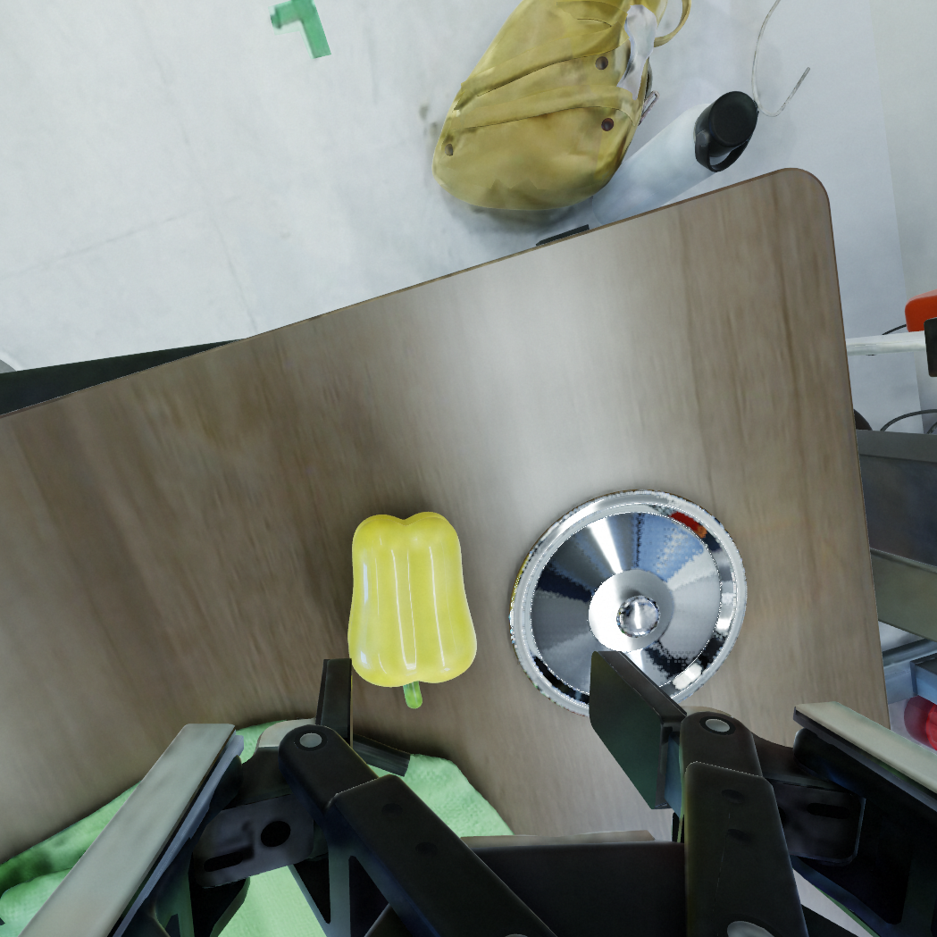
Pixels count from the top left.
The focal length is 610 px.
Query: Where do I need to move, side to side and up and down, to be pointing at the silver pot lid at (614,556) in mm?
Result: right 72 mm and up 14 mm
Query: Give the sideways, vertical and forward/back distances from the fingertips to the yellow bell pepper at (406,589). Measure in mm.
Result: left 14 mm, up 13 mm and forward 37 mm
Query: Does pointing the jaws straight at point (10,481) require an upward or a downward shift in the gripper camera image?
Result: up
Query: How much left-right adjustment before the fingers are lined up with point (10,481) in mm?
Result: left 156 mm
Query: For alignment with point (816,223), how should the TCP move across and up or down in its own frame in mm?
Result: right 137 mm and up 136 mm
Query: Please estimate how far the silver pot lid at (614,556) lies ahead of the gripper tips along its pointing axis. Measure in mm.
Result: about 76 mm
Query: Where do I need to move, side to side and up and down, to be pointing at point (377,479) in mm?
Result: left 22 mm and up 45 mm
